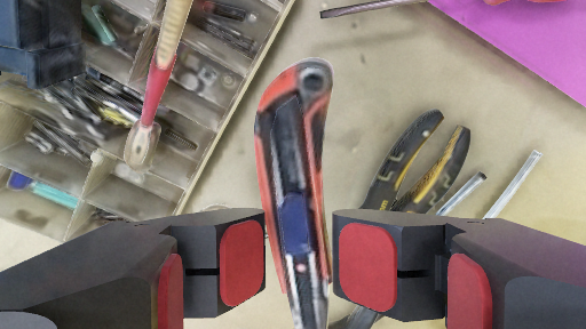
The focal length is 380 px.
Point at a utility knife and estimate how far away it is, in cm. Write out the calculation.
Pixel: (278, 161)
Edges: (259, 192), (323, 193)
Size in pixels = sqrt((323 - 259)^2 + (193 - 192)^2) = 64 px
Physical size: about 3.1 cm
Distance from the camera = focal length * physical size / size in pixels = 380 * 3.1 / 64 = 18.4 cm
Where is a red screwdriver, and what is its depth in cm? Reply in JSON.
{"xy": [355, 9], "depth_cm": 21.1}
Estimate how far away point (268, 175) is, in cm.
18.2
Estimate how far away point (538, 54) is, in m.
0.232
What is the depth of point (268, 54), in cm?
25.7
